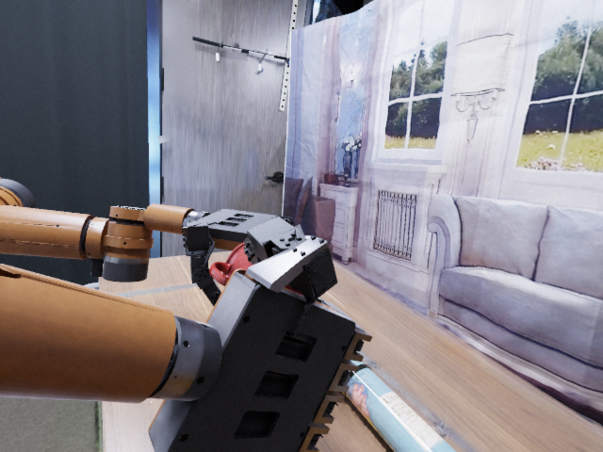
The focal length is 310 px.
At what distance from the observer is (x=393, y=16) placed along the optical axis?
0.884 m

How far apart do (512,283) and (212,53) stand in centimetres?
203.0

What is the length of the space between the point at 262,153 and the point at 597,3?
197.1cm

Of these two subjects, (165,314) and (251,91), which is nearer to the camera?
(165,314)

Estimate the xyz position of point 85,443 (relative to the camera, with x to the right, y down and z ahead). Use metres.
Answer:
(-0.882, 0.886, 1.274)

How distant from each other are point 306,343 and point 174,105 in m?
2.013

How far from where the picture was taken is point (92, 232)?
0.563 meters

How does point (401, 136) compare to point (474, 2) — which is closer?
point (474, 2)

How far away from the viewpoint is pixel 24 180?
1630mm

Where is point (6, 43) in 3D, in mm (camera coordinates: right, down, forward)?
(-1374, -848, 1453)

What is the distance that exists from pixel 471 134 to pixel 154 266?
3.052ft

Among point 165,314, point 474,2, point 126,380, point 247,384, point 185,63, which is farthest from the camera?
point 185,63

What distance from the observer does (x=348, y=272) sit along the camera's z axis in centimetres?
108.3

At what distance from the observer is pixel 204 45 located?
1.917 metres

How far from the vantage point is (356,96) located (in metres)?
1.010

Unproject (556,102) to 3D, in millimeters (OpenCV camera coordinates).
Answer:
(468, -228, 574)

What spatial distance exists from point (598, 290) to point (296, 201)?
101.0 cm

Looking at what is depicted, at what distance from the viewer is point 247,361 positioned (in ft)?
0.668

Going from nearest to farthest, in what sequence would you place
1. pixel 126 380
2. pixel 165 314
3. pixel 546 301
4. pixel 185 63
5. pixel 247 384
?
pixel 126 380 → pixel 165 314 → pixel 247 384 → pixel 546 301 → pixel 185 63

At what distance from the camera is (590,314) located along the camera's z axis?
546mm

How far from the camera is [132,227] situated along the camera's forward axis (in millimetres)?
582

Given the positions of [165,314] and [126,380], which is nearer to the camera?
[126,380]

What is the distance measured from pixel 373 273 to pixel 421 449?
61.1 cm
